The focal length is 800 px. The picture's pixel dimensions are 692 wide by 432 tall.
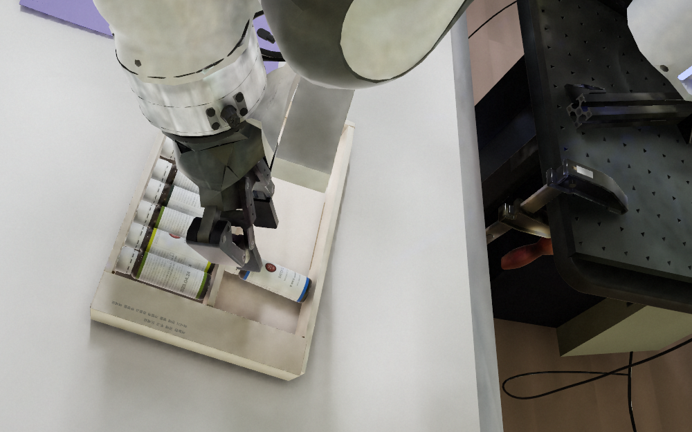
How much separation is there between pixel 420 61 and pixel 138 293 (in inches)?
13.16

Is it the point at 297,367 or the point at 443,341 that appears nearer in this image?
the point at 297,367

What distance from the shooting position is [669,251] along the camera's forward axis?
896 millimetres

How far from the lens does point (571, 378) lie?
5.704ft

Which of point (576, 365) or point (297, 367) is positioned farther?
point (576, 365)

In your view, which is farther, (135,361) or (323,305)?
(323,305)

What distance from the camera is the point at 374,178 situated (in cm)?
84.2

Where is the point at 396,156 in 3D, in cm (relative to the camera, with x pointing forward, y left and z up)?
(86.9, -5.5, 6.4)

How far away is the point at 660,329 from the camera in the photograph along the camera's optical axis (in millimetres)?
1708

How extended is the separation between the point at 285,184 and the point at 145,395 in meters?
0.252

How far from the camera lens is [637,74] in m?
1.027

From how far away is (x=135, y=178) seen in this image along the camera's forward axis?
731 mm

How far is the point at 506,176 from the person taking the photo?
5.128ft

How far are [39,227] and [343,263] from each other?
277 mm

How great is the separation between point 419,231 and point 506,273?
0.753 metres

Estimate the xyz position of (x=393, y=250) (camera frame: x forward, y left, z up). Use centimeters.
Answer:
(80.6, -4.8, -3.5)

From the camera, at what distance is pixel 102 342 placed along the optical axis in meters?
0.648
